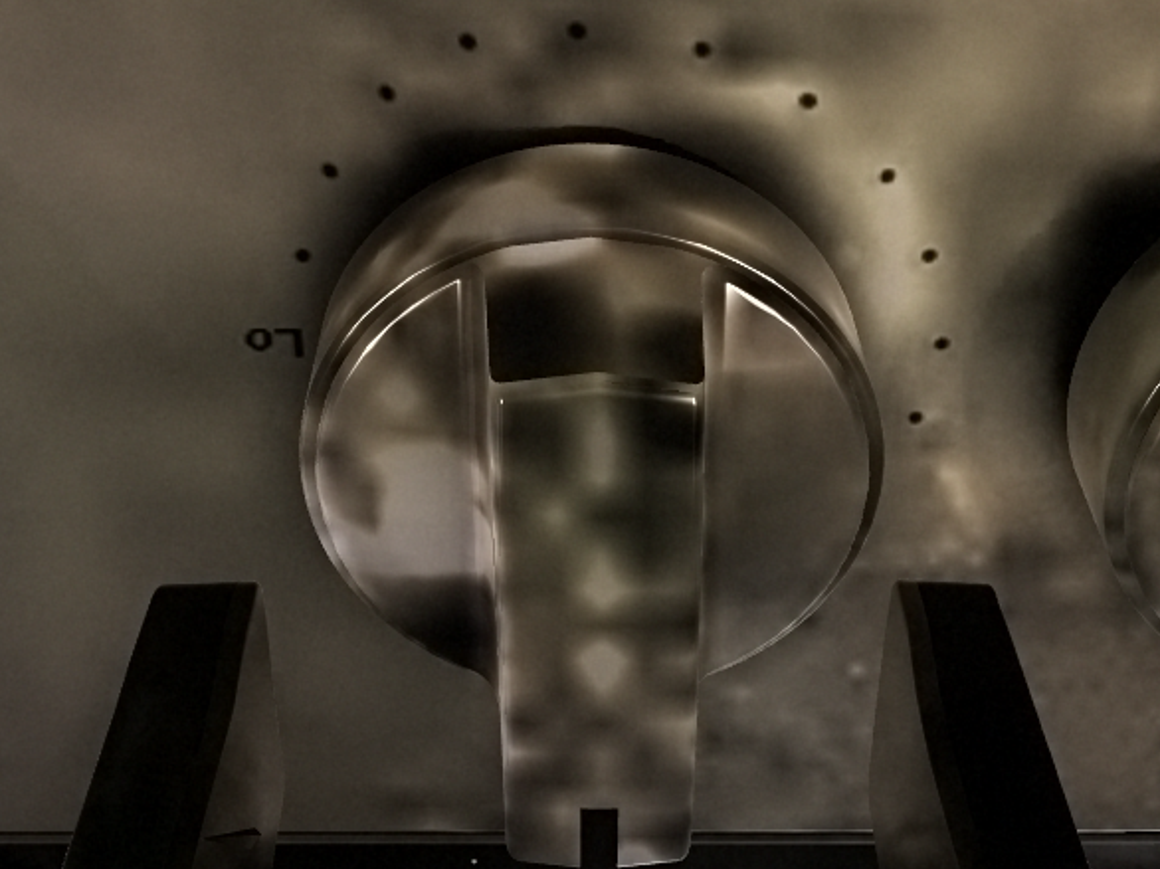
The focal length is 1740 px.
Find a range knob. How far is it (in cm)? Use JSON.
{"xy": [612, 349], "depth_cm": 12.4}
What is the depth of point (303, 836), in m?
0.209
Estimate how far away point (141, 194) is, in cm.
15.8
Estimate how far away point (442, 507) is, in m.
0.148
